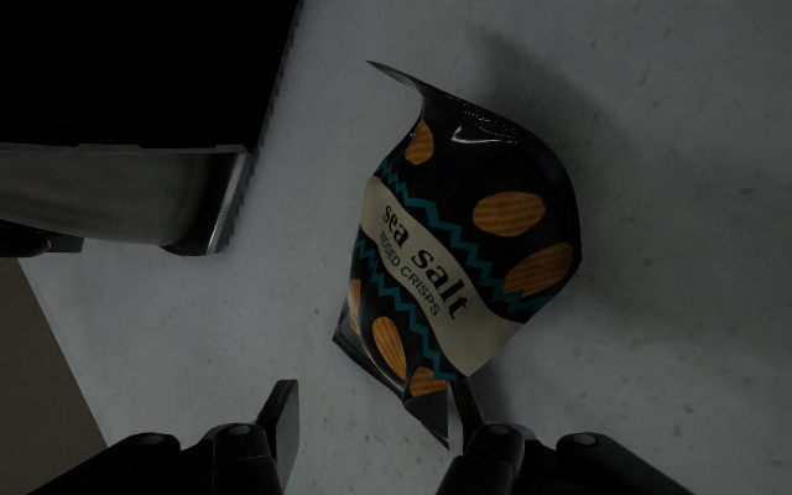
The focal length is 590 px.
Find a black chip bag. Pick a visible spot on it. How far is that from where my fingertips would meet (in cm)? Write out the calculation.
Where the fingertips would meet: at (374, 410), depth ~ 18.7 cm
Black chip bag: at (478, 253), depth ~ 21.9 cm
Ahead = object depth - fingertip depth = 21.9 - 18.7 = 3.2 cm
Right of the fingertips ~ 3.7 cm
Down from the fingertips ~ -4.9 cm
Distance = sqrt(ahead**2 + right**2 + down**2) = sqrt(3.2**2 + 3.7**2 + (-4.9)**2) = 6.9 cm
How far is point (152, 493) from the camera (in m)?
0.128
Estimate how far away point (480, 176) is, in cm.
22.5
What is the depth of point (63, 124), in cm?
32.3
